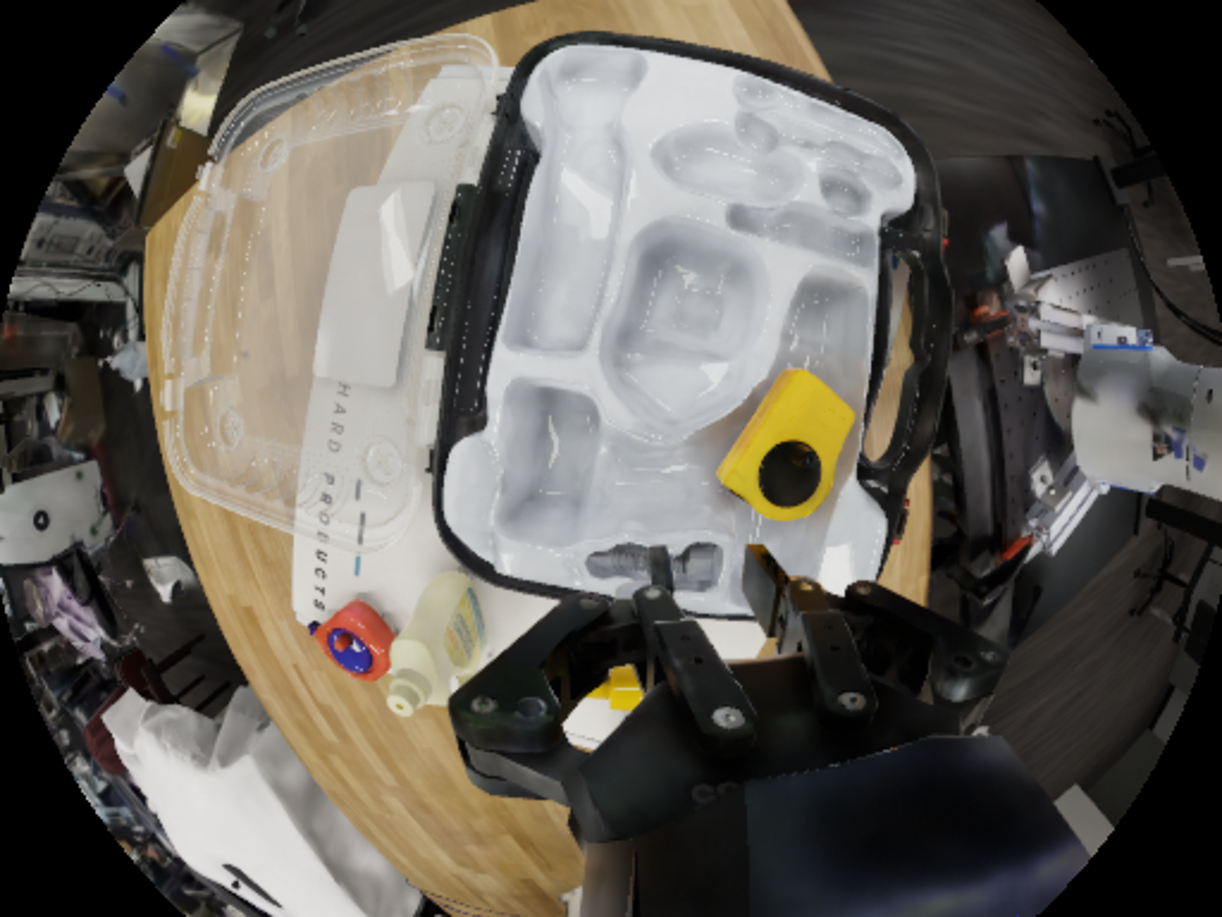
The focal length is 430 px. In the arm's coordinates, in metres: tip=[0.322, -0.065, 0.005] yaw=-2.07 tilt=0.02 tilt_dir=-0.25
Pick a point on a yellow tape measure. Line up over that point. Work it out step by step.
Yellow tape measure: pixel (791, 481)
Where the gripper would land: (701, 558)
Offset right in the image ≈ 0.040 m
Offset up in the image ≈ 0.031 m
Image right, in the arm's axes = (cos(yaw), sin(yaw)) = (cos(-2.07), sin(-2.07)) = (-0.479, -0.878)
Image up, in the arm's axes = (-sin(yaw), cos(yaw)) = (0.878, -0.479)
Move = offset right · image right + offset up · image up = 0.040 · (-0.479, -0.878) + 0.031 · (0.878, -0.479) = (0.008, -0.050) m
Goal = tip + move = (0.322, -0.065) + (0.008, -0.050) = (0.330, -0.115) m
Distance to move = √(0.008² + (-0.050)²) = 0.051 m
Already lined up (within 0.02 m)? 0.051 ≥ 0.02, so no
